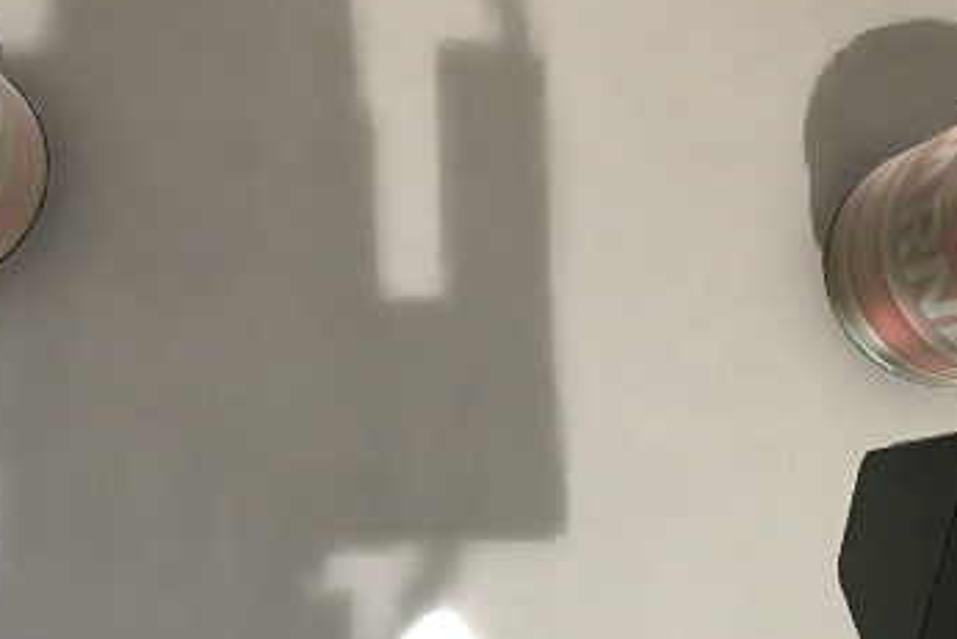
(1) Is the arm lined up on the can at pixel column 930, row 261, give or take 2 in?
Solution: Nope.
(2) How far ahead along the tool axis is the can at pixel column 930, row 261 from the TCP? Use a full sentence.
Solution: Measured along the approach axis, the fingertips are short of the can at pixel column 930, row 261 by 6.1 in.
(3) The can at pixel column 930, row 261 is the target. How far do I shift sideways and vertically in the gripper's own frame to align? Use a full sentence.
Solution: Aligning the claw with the can at pixel column 930, row 261 in the gripper's own frame takes 4.5 in right and 3.2 in down.
